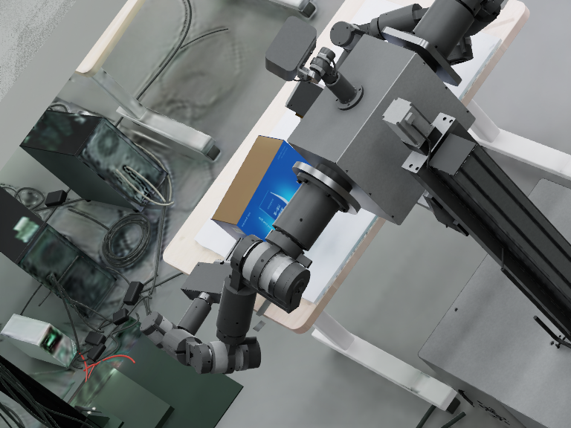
What's the additional depth of the power supply at column 36, row 340 compared with the spot at column 381, row 98 (feet)?
Answer:
about 6.2 ft
Give me the depth of the spot at column 10, row 341. Measure in feet.
Answer:
about 19.4 ft
Need to know if the spot at column 306, row 299 is further from the camera than the spot at column 65, row 311.
Answer:
no
So how far away from us is the spot at column 374, row 247 in this picture (feet)?
Answer:
about 17.5 ft
